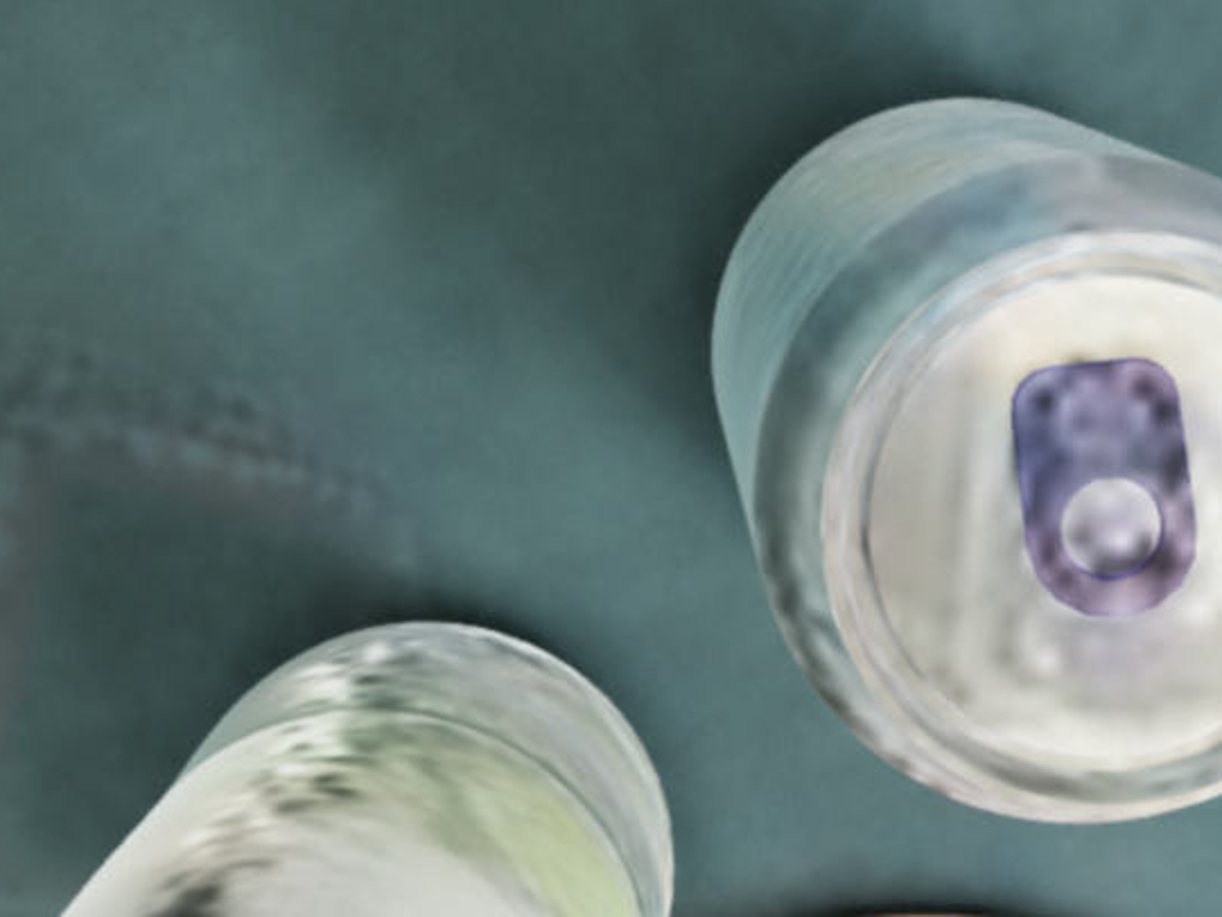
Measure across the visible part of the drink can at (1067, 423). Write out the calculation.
Actual span: about 6.4 cm
Edges: (929, 785), (1169, 158)
Apparent span = sqrt((1169 - 929)^2 + (785 - 158)^2) = 671 px
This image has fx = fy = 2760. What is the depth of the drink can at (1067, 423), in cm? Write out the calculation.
Depth = focal length * actual span / apparent span = 2760 * 6.4 / 671 = 26.3 cm
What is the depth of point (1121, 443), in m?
0.255
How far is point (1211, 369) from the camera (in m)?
0.255
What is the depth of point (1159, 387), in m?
0.254
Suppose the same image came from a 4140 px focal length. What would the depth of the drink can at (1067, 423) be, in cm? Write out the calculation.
Depth = focal length * actual span / apparent span = 4140 * 6.4 / 671 = 39.5 cm
